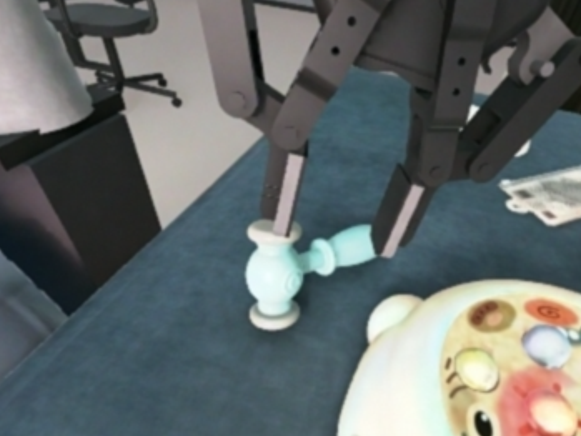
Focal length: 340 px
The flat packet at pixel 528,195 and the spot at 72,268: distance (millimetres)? 592 millimetres.
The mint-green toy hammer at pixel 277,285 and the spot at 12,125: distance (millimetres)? 354 millimetres.
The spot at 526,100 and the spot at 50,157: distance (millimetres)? 463 millimetres.
